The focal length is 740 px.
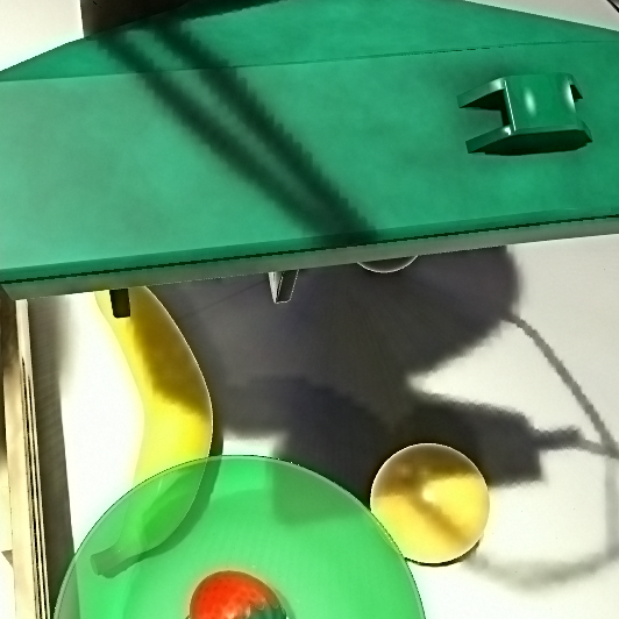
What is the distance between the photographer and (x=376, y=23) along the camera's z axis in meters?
0.145

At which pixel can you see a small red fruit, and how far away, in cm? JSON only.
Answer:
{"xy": [229, 600], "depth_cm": 32.9}

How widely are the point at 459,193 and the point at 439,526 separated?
259 mm

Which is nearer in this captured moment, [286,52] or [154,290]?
[286,52]

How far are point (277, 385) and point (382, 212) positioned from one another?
12.50 inches

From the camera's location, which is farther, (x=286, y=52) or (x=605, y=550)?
(x=605, y=550)

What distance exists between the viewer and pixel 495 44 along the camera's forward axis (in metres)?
0.145

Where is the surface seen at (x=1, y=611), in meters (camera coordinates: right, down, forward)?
(-0.149, 0.146, 0.343)

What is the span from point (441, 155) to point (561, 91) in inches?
0.95

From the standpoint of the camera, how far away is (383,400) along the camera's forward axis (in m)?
0.449

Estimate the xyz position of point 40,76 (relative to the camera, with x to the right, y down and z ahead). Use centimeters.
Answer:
(-4.5, -3.9, 12.3)

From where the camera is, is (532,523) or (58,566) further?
(532,523)

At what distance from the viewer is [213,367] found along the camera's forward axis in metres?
0.441

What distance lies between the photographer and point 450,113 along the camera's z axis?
13.9 centimetres

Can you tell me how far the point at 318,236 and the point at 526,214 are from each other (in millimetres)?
40

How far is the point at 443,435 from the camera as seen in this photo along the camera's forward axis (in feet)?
1.455

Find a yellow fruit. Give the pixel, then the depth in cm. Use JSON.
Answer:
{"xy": [424, 479], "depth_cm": 36.6}

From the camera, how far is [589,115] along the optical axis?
5.78 inches

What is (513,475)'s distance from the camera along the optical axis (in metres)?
0.438
